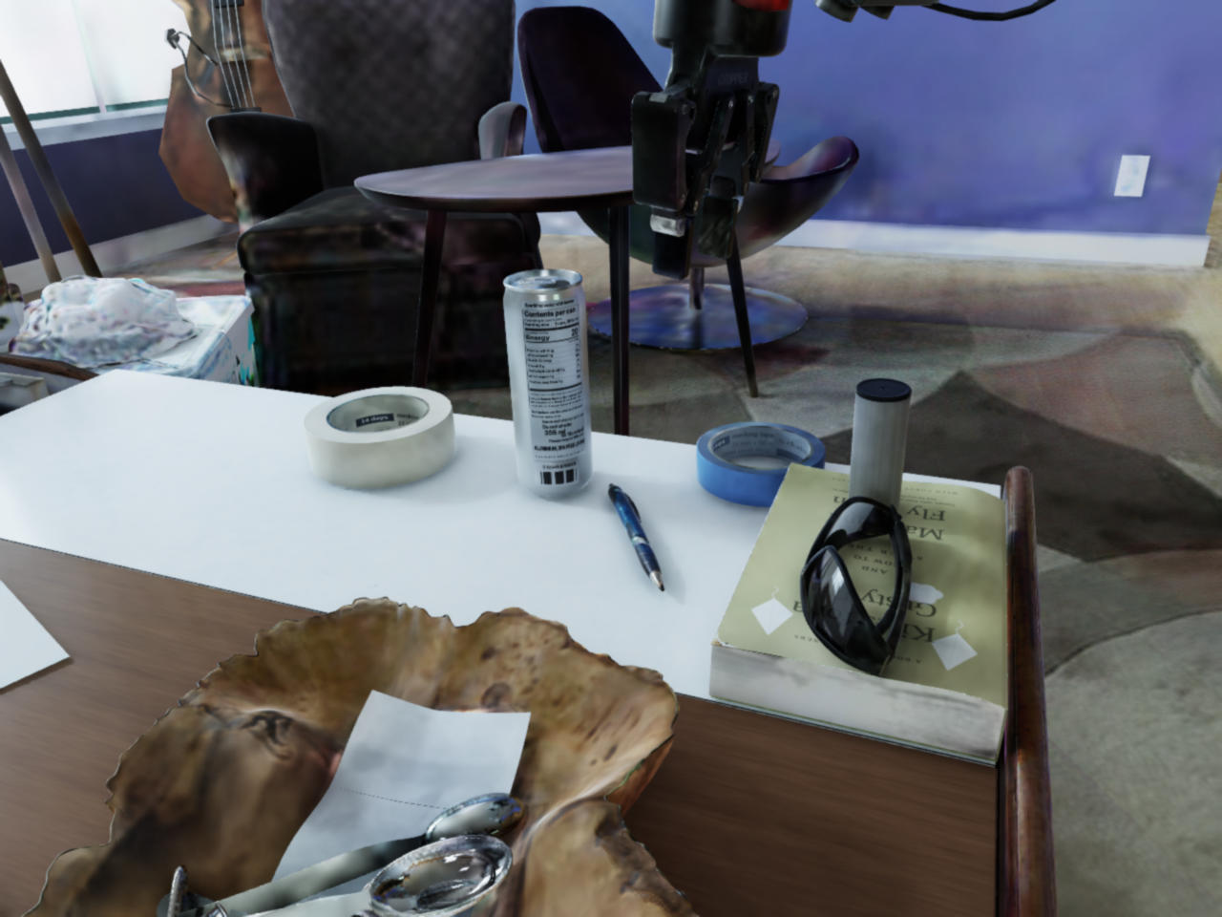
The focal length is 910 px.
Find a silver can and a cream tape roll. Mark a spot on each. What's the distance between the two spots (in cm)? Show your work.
Silver can: at (543, 303), depth ≈ 59.9 cm
Cream tape roll: at (402, 432), depth ≈ 68.7 cm
Gap across the image ≈ 14.0 cm
Depth gap = 68.7 − 59.9 = 8.8 cm
Distance = √(gap across the image² + depth gap²) = √(14.0² + 8.8²) = 16.5 cm
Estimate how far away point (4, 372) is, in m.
1.01
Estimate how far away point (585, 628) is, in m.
0.52
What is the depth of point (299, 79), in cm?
210.0
